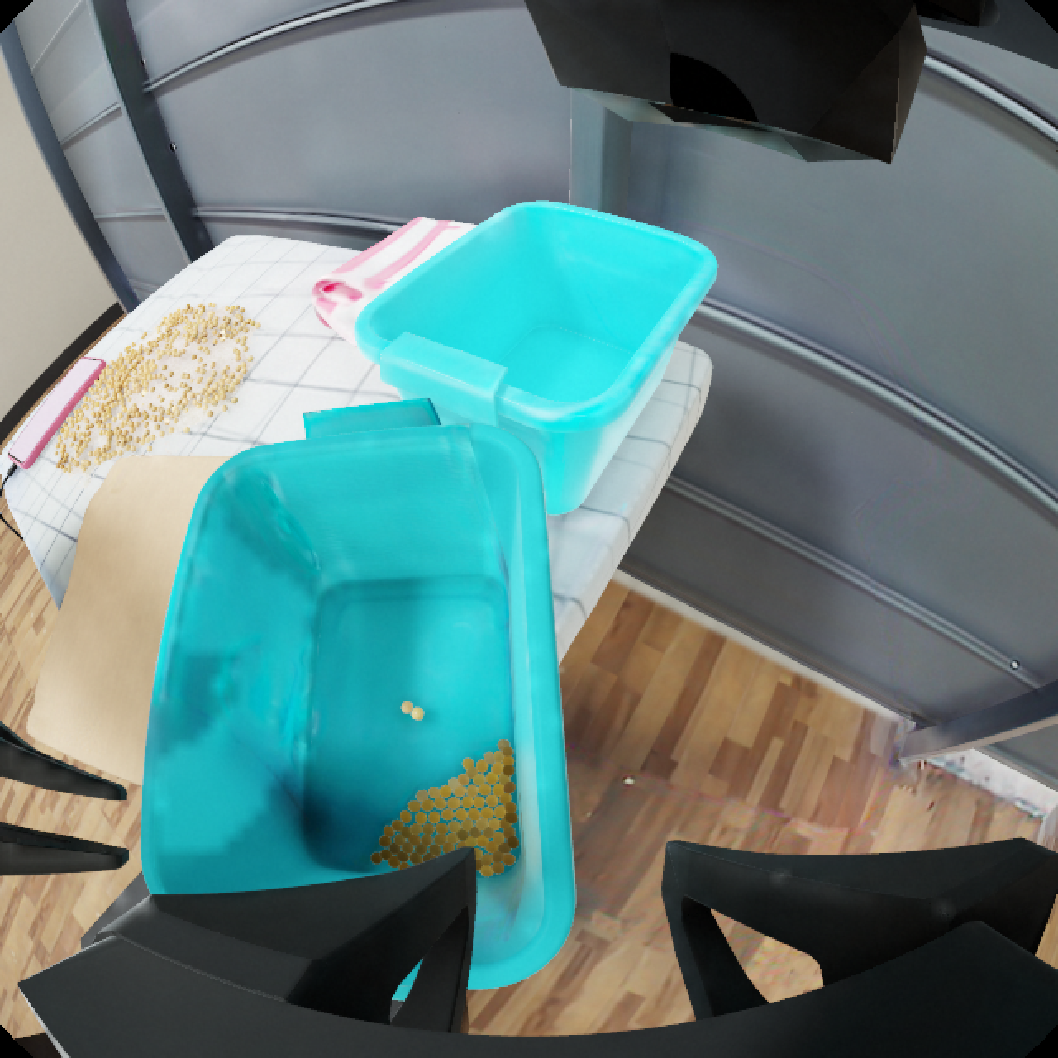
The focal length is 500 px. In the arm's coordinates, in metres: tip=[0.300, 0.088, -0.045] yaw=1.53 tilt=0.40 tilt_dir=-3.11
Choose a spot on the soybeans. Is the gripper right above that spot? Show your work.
Soybeans: at (506, 784)
Spot straight below the gripper: (565, 856)
Error right in the picture ≈ -0.023 m
Error up in the picture ≈ 0.022 m
Picture right, in the arm's axes = (cos(yaw), sin(yaw)) = (cos(1.53), sin(1.53)) = (0.041, 0.999)
Picture up, in the arm's axes = (-sin(yaw), cos(yaw)) = (-0.999, 0.041)
Move = error right * picture right + error up * picture up = -0.023 * (0.041, 0.999) + 0.022 * (-0.999, 0.041) = (-0.023, -0.022) m
Target = tip + move = (0.300, 0.088) + (-0.023, -0.022) = (0.277, 0.066) m
Length of the move = sqrt((-0.023)^2 + (-0.022)^2) = 0.032 m
Lined up (within 0.02 m)? 0.032 >= 0.02, so no
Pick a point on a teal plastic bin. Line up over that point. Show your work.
Teal plastic bin: at (286, 686)
Spot straight below the gripper: (565, 856)
Error right in the picture ≈ -0.130 m
Error up in the picture ≈ 0.060 m
Picture right, in the arm's axes = (cos(yaw), sin(yaw)) = (cos(1.53), sin(1.53)) = (0.041, 0.999)
Picture up, in the arm's axes = (-sin(yaw), cos(yaw)) = (-0.999, 0.041)
Move = error right * picture right + error up * picture up = -0.130 * (0.041, 0.999) + 0.060 * (-0.999, 0.041) = (-0.065, -0.127) m
Target = tip + move = (0.300, 0.088) + (-0.065, -0.127) = (0.235, -0.039) m
Length of the move = sqrt((-0.065)^2 + (-0.127)^2) = 0.143 m
Lined up before the move (within 0.02 m)? 0.143 >= 0.02, so no
